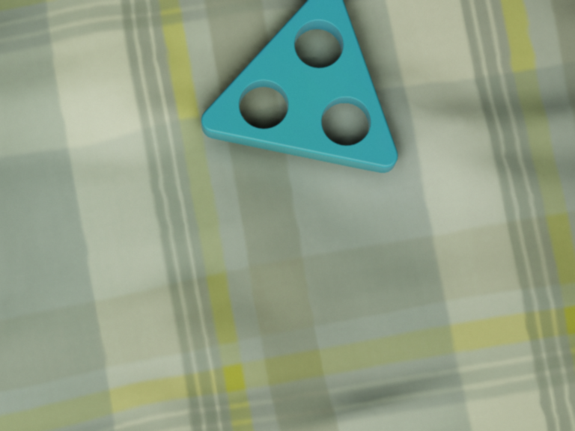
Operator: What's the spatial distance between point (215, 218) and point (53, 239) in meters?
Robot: ~0.043 m.
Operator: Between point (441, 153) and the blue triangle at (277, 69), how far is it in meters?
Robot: ~0.048 m.
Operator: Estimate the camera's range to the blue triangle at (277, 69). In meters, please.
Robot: ~0.459 m.
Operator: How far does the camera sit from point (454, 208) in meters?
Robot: ~0.461 m.
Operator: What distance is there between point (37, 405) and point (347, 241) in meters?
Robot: ~0.091 m.
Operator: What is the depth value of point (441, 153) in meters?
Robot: ~0.461 m.
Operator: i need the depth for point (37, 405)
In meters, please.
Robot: ~0.450 m.
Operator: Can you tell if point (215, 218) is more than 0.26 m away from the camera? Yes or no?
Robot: Yes.
